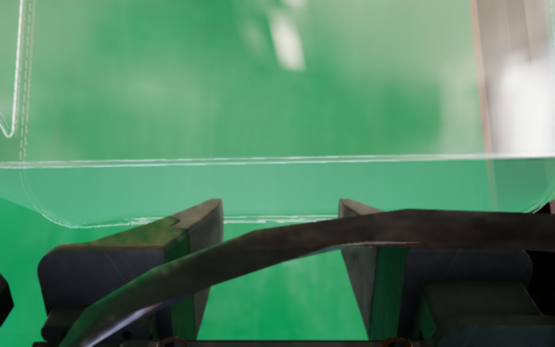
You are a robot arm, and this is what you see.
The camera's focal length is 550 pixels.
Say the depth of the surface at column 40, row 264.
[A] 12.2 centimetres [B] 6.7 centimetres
[A] 12.2 centimetres
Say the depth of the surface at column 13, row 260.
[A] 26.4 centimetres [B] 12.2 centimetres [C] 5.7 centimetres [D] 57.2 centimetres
[A] 26.4 centimetres
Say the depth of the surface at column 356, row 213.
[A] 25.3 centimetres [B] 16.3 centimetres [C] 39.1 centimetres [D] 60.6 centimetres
[B] 16.3 centimetres
